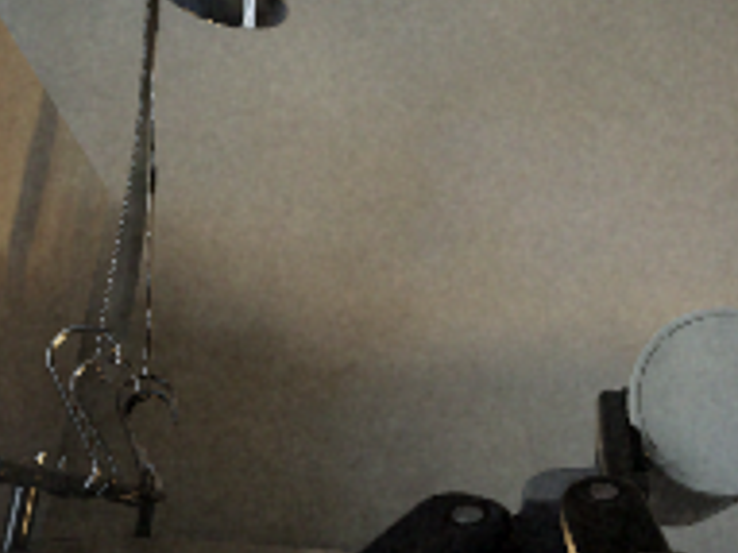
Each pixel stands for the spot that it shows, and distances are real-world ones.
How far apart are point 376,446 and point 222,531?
131 millimetres

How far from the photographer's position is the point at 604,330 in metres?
0.777

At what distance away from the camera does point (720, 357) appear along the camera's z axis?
141 millimetres

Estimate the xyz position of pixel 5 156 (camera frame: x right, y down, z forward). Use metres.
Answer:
(-0.184, -0.060, 0.558)

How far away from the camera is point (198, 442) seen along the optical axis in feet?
2.416

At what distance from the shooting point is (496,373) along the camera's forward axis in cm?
76.2

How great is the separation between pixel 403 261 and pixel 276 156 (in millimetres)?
132

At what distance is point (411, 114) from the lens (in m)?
0.818

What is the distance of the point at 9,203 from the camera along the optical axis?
571 millimetres

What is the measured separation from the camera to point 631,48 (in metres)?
0.851

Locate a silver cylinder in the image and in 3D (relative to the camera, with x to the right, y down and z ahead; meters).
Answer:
(728,388), at (0.059, 0.018, 0.139)

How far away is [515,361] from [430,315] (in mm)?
82

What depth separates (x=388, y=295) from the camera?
77.5cm

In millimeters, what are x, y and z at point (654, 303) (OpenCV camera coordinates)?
(258, 22, 787)
